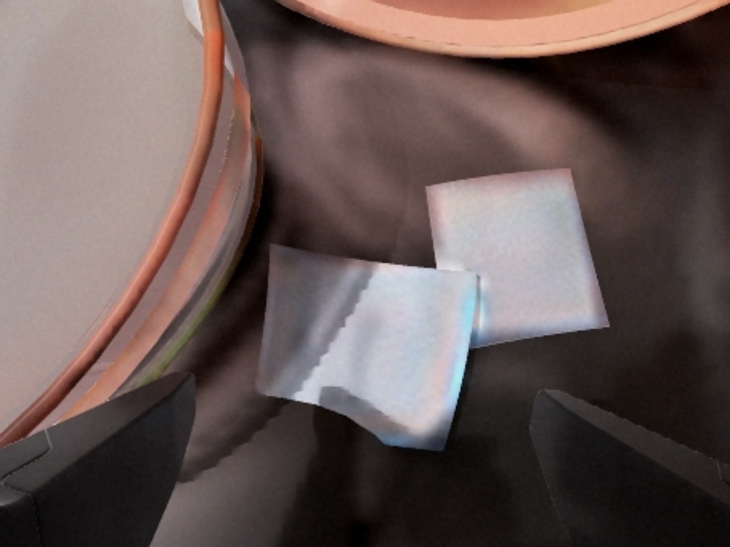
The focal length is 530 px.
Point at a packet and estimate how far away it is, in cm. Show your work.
Location: (491, 212)
Edges: (503, 174), (529, 336)
Span in pixels = √((529 − 503)² + (336 − 174)²) = 164 px
Real span ≈ 4.8 cm
Distance = focal length × real span / span in pixels = 530 × 4.8 / 164 = 15.5 cm
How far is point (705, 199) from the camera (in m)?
0.159
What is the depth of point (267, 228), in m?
0.158
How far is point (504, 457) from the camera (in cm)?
14.8
